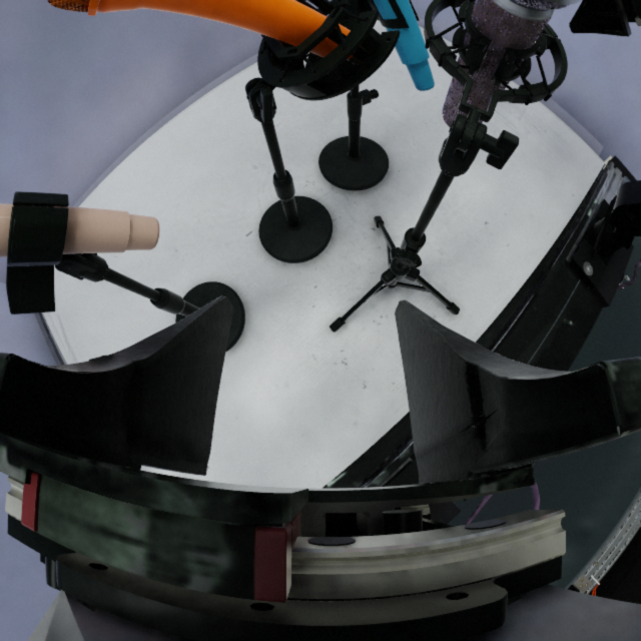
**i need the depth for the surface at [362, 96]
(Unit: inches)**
roughly 13.1 in

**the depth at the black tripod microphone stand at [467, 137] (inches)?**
roughly 5.3 in

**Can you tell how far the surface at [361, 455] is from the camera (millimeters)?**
roughly 408 mm

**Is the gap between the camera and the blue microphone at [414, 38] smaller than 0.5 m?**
yes

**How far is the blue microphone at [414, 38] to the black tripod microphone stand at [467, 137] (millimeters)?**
roughly 182 mm

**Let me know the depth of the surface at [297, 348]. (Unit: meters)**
roughly 0.437 m

